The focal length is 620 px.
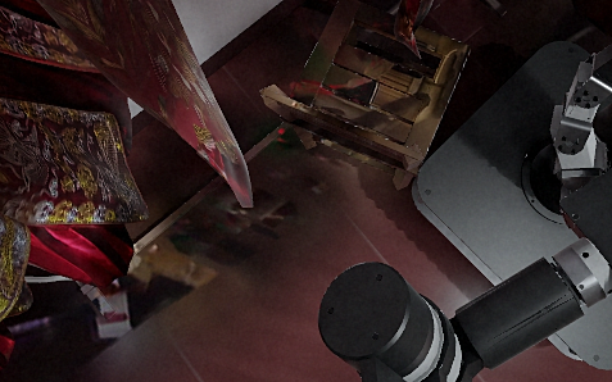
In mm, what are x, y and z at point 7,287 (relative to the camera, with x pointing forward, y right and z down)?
(575, -266, 83)

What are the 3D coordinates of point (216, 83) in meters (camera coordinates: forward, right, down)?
(1.904, -0.278, -0.335)

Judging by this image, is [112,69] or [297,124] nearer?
[112,69]

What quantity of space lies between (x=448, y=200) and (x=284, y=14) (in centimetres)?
84.0

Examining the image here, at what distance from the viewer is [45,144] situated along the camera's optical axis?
783mm

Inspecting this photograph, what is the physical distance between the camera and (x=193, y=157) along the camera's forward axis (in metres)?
1.881

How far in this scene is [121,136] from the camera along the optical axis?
1.036 m

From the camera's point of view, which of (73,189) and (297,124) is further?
(297,124)

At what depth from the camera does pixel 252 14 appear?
1.765m

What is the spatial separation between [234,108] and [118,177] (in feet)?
3.135

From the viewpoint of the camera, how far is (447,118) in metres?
1.835

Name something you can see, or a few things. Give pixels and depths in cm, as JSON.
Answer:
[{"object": "wooden chair", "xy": [308, 92], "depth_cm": 148.6}]

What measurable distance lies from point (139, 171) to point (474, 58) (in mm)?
1067

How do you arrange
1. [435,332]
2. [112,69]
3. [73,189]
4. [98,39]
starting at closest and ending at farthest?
[435,332]
[98,39]
[112,69]
[73,189]

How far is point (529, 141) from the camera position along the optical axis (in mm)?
1418

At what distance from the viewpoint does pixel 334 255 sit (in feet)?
5.945

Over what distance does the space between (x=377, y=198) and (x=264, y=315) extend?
18.17 inches

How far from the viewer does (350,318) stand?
42.8 centimetres
